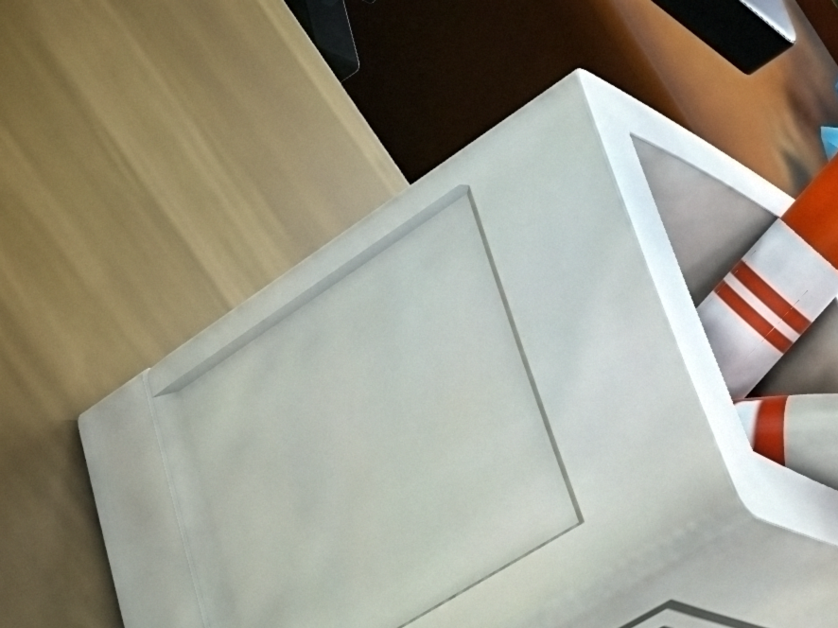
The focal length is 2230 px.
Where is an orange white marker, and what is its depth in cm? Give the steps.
Pixel: (773, 270)
Opposite edges: (722, 279), (793, 342)
Size in the image = sqrt((793 - 722)^2 + (342 - 279)^2) = 95 px
Real size ≈ 1.4 cm
Depth = focal length * real size / size in the image = 2230 * 1.4 / 95 = 32.9 cm
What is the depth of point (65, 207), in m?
0.354
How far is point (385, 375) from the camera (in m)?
0.296
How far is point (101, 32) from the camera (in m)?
0.392
